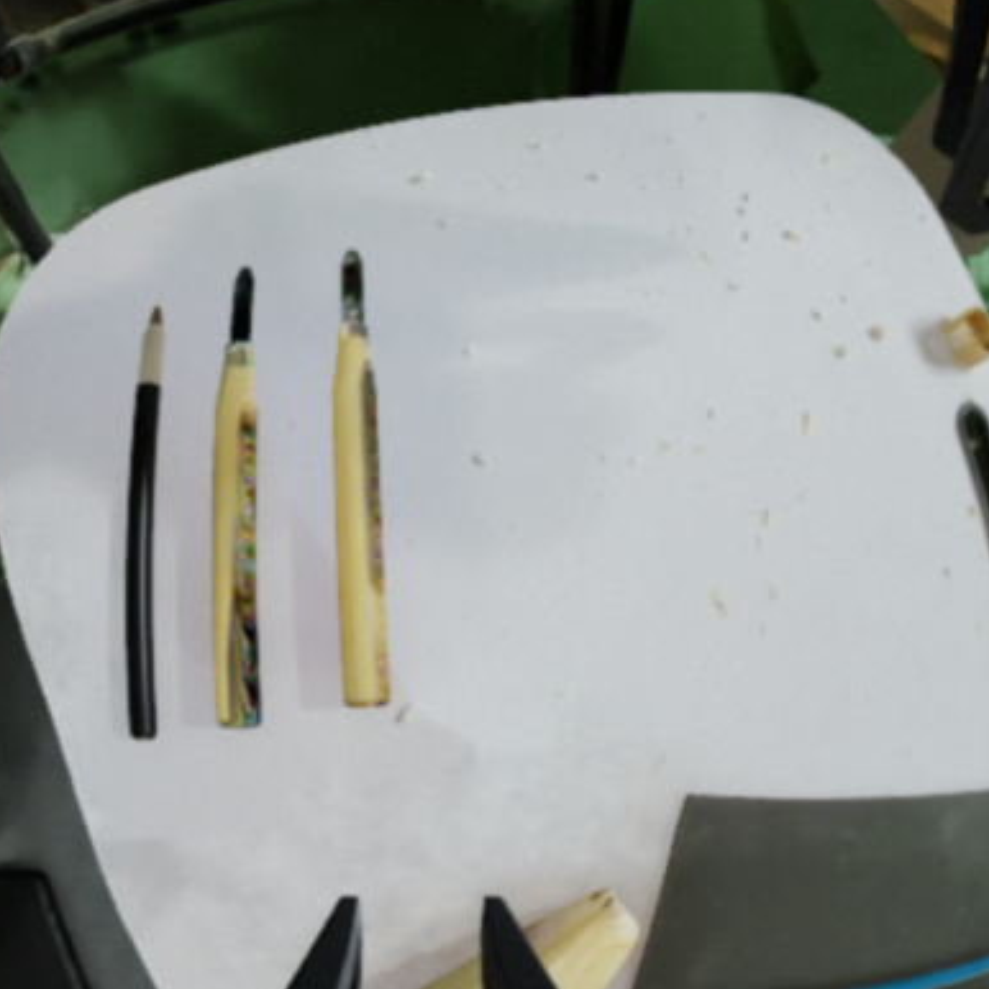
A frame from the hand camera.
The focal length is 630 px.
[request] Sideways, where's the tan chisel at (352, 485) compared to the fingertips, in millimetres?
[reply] Should be 18 mm left.
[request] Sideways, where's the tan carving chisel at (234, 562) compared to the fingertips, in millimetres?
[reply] Should be 50 mm left.
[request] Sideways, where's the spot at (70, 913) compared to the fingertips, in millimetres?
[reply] Should be 154 mm left.
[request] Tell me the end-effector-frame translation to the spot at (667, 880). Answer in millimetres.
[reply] Move 72 mm right, 47 mm down and 38 mm forward.
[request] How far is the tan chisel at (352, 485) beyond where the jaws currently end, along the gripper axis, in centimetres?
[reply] About 8.5 cm along the axis.
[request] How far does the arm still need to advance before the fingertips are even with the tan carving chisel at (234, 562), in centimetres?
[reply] Still 7.6 cm.
